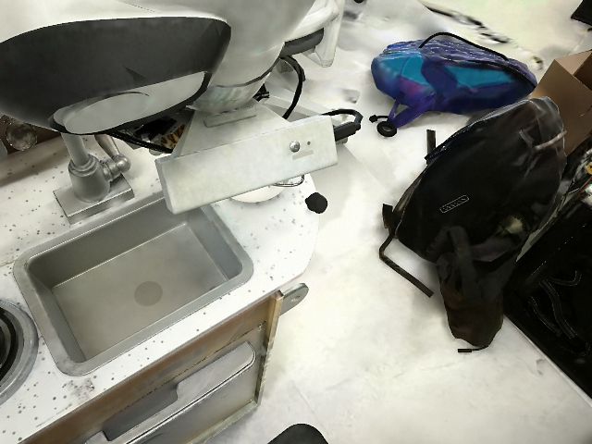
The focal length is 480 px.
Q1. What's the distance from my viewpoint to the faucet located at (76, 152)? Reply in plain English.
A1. The z-distance from the camera to the faucet located at (76, 152) is 0.574 metres.

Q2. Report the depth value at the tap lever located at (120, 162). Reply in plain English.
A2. From the viewpoint of this photo, the tap lever located at (120, 162) is 0.634 metres away.

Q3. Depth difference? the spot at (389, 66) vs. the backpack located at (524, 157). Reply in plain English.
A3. The camera's distance to the spot at (389, 66) is greater than its distance to the backpack located at (524, 157) by 0.385 metres.

